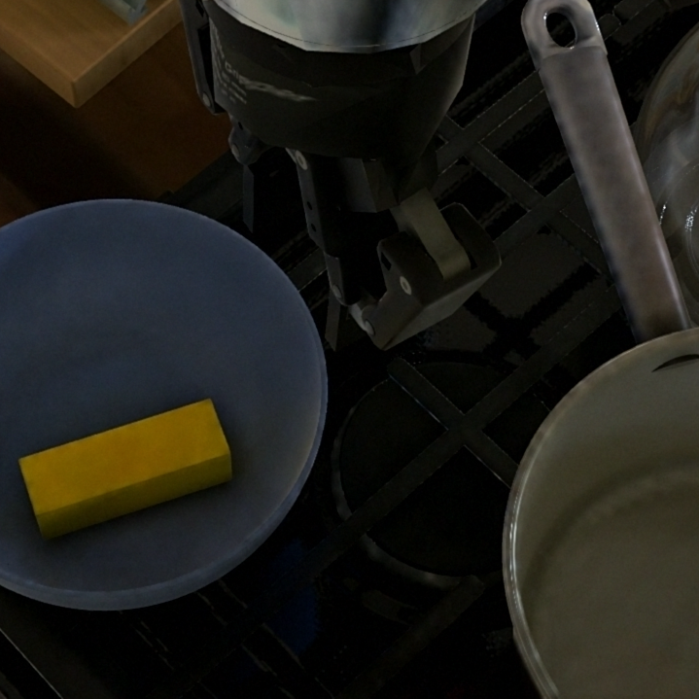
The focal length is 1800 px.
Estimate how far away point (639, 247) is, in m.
0.69
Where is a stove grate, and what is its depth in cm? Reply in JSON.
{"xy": [62, 652], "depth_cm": 71.1}
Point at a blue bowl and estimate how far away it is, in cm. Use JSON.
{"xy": [24, 307], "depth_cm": 75.8}
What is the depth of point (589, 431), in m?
0.68
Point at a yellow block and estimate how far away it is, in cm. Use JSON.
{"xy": [106, 465], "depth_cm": 71.7}
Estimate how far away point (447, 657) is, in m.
0.77
